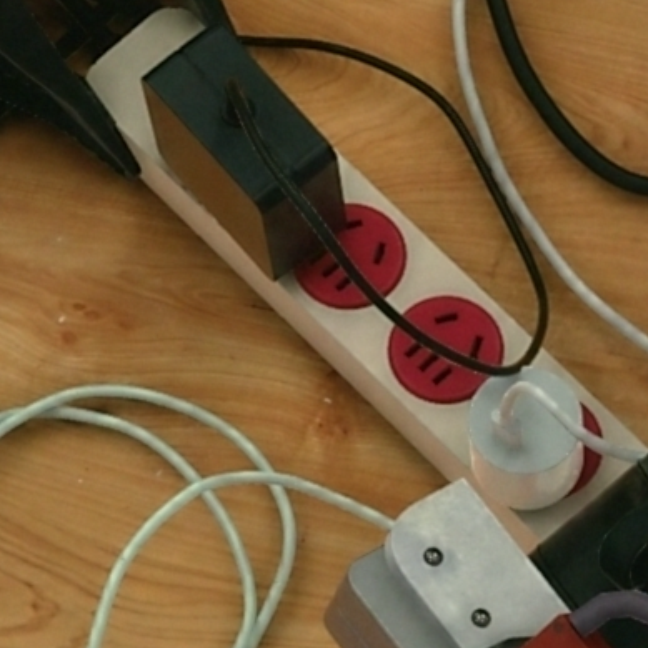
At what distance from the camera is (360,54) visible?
50.47 inches

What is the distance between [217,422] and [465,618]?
0.30m

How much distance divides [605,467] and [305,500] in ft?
0.33

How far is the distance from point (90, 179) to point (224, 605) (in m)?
0.16

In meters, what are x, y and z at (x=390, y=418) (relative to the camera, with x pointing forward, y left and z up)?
(1.246, -0.021, -0.031)

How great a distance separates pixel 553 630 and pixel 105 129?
1.206ft

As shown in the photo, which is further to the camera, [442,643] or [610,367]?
[610,367]

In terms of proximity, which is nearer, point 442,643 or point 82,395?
point 442,643

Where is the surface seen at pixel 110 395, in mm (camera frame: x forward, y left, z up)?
(1253, 69, -23)

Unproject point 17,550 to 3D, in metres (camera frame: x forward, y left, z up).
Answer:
(1.242, 0.098, -0.073)

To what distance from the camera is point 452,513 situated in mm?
979

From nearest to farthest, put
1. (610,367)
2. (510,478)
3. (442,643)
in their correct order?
(442,643)
(510,478)
(610,367)

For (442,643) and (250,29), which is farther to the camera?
(250,29)

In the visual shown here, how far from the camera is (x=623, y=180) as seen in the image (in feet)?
4.17

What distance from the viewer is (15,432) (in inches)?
49.51

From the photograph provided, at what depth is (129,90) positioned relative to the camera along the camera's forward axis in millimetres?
1268

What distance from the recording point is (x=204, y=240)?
1279mm

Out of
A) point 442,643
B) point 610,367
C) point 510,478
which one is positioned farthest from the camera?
point 610,367

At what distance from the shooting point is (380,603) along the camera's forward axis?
0.96m

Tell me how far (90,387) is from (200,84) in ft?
0.38

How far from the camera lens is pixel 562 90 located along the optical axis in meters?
1.29

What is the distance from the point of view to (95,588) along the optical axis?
123.6cm

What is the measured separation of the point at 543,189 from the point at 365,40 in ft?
0.27
